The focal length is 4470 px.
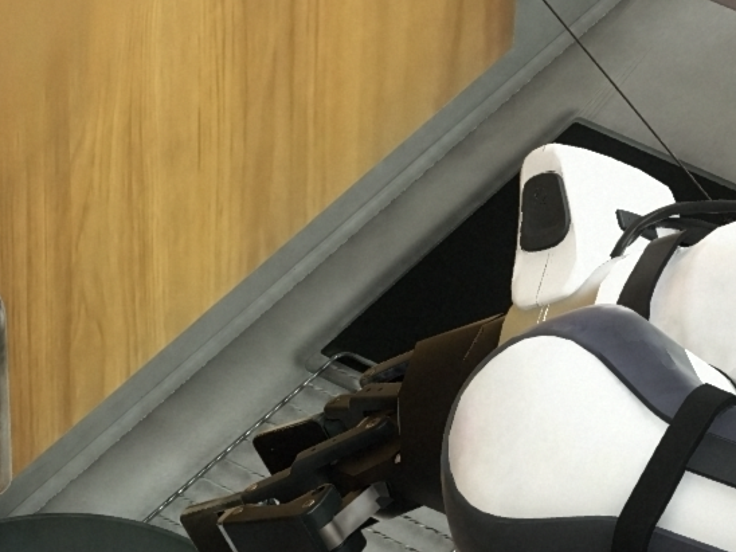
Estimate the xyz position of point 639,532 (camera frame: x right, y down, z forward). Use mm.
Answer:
(85, 80, 1394)

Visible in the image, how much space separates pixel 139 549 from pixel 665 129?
1.741 feet

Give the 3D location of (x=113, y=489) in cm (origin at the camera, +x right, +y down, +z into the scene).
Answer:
(-14.6, 12.2, 255.4)

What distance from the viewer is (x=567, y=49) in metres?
2.894

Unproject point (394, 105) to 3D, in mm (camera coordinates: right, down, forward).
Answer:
(12, -76, 1981)

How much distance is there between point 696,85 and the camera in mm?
2868

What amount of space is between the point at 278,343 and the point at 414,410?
103.3cm

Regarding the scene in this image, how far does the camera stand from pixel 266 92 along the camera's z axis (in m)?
1.875

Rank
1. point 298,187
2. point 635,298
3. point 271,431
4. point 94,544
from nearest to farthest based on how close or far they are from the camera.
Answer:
point 635,298
point 271,431
point 298,187
point 94,544

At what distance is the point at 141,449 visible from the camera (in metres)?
2.581

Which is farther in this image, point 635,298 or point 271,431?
point 271,431

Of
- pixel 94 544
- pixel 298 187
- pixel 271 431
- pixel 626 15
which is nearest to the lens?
pixel 271 431

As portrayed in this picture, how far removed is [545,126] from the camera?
282.9 centimetres

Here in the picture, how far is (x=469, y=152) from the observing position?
110.49 inches

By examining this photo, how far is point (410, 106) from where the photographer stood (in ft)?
6.546

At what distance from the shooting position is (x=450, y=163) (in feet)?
9.178

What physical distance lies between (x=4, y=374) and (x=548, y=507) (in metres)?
0.358

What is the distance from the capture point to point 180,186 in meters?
1.844

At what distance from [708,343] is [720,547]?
15.8cm

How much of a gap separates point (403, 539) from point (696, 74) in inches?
19.07

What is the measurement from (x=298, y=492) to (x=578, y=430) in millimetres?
271

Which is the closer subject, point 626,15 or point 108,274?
point 108,274

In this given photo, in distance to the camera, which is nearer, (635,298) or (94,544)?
(635,298)
